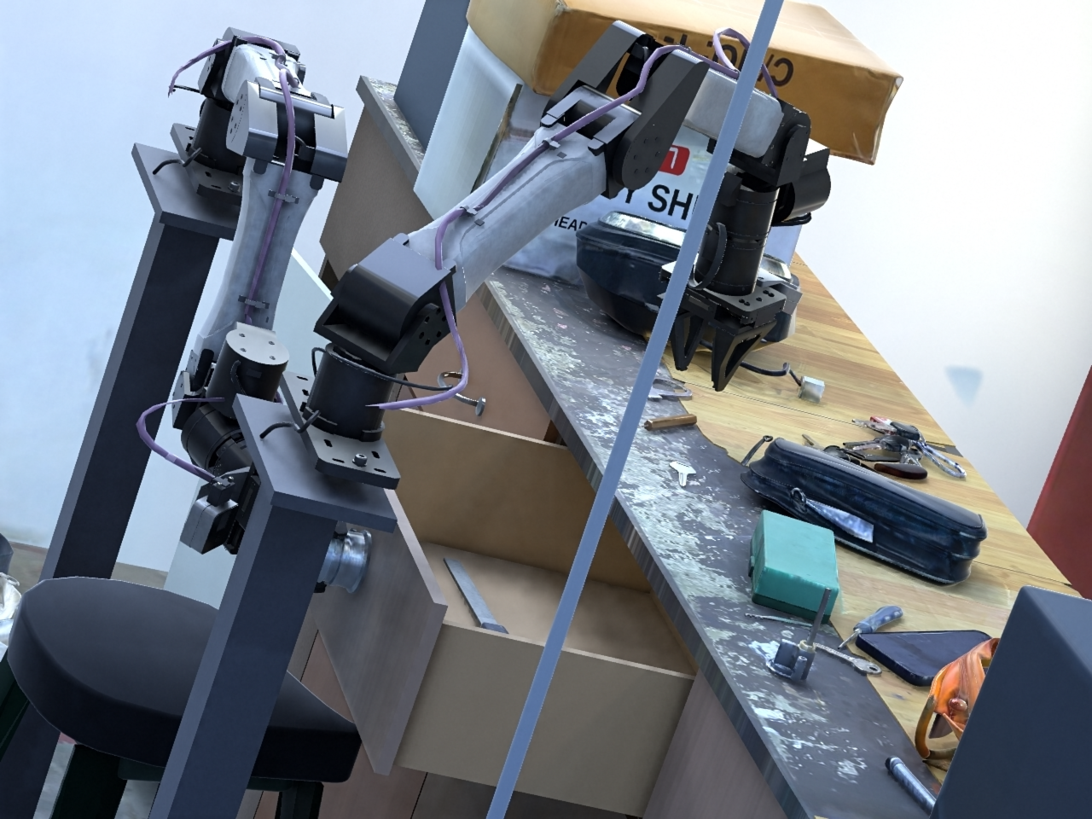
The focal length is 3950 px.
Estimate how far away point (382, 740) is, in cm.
313.1
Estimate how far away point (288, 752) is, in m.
3.551
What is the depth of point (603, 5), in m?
3.852
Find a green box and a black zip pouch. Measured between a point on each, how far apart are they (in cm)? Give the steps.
Green box: at (806, 554), depth ≈ 331.1 cm
Black zip pouch: at (941, 543), depth ≈ 346.6 cm
Gap across the image ≈ 12.9 cm
Depth gap = 346.6 - 331.1 = 15.5 cm
Straight-line distance = √(gap across the image² + depth gap²) = √(12.9² + 15.5²) = 20.2 cm
